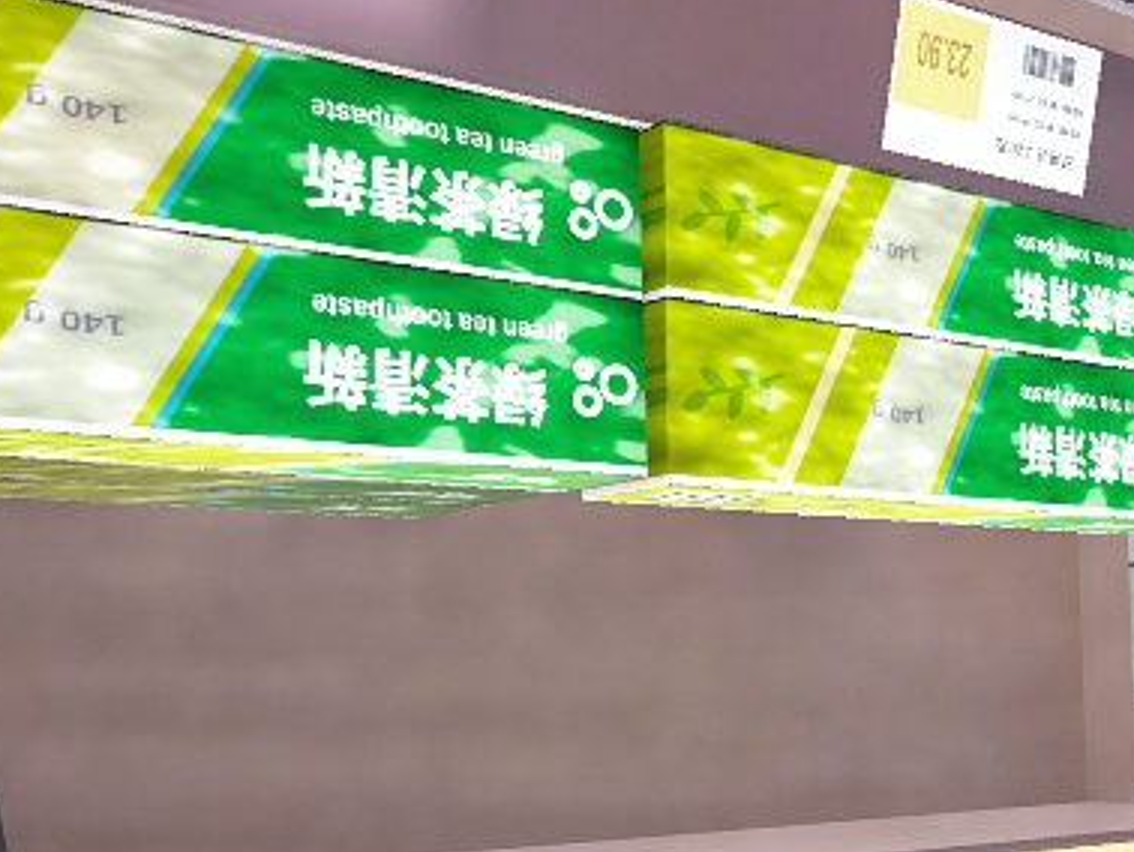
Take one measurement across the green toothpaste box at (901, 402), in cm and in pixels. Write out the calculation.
True size ≈ 5.6 cm
Endpoints: (894, 518), (906, 333)
Size in pixels = sqrt((906 - 894)^2 + (518 - 333)^2) = 185 px
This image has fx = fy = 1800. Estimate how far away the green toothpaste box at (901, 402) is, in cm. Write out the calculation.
Distance from the camera = focal length * true size / size in pixels = 1800 * 5.6 / 185 = 54.5 cm
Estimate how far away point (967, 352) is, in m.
0.522
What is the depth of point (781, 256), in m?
0.479
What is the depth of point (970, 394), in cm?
52.2
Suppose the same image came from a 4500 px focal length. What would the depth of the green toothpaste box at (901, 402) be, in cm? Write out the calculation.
Distance from the camera = focal length * true size / size in pixels = 4500 * 5.6 / 185 = 136.2 cm
